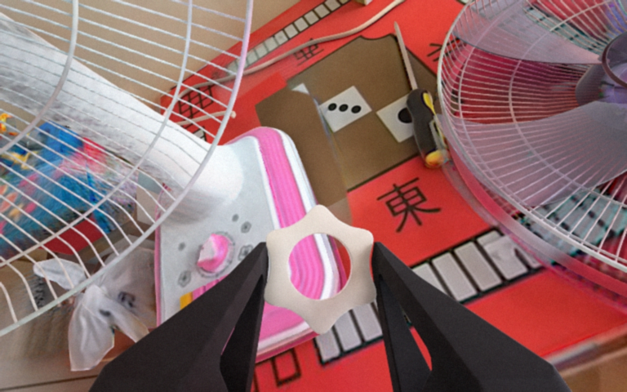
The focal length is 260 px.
(1) how far sideways is the pink ring at (x=558, y=258) from the tool tip
Solution: Right 0.203 m.
(2) Determine the axial distance between the fingertips and the pink ring at (x=558, y=258).
Solution: 0.065 m.
(3) Tell me the sideways distance I'd have to cover to line up with the power cord at (x=353, y=32).
Solution: Right 0.066 m.
(4) What distance along the pointing axis separates the jaws from the power cord at (x=353, y=32)?
Solution: 0.436 m.
